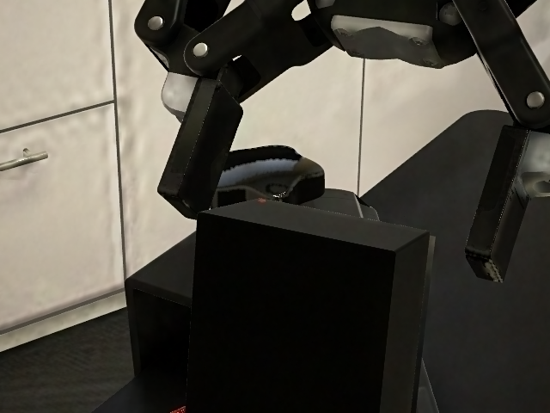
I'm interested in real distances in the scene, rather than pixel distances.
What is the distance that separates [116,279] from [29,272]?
0.516 feet

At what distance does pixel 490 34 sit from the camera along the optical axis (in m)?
0.35

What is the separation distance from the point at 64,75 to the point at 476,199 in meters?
1.25

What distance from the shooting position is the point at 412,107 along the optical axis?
230.7 centimetres

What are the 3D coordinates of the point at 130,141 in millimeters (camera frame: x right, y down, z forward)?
(-216, -97, 1979)

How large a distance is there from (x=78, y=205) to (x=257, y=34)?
1616mm

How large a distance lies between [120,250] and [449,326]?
149.4 cm

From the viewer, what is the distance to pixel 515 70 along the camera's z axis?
1.141ft

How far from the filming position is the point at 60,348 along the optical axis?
6.602 ft

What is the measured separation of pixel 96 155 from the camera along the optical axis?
6.408ft

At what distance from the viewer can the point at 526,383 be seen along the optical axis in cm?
55.9

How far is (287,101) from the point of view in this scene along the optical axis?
212.9 centimetres

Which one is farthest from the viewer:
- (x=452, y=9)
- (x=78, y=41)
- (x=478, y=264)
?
(x=78, y=41)

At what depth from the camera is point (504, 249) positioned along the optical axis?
34.7 centimetres

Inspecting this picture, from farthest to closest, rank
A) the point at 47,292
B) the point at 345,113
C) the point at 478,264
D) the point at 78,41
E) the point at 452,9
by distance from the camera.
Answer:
the point at 345,113
the point at 47,292
the point at 78,41
the point at 452,9
the point at 478,264

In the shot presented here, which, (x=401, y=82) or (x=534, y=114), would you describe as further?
(x=401, y=82)

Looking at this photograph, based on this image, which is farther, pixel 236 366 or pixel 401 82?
pixel 401 82

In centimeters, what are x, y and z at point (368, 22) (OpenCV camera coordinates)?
(2.6, -5.2, 37.3)

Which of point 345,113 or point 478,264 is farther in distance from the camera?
point 345,113

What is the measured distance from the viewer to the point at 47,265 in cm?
198.5

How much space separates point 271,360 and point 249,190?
0.625 feet

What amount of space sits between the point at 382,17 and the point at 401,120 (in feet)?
6.38

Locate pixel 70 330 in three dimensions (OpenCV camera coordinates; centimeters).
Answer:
(-31.8, 19.3, 205.4)
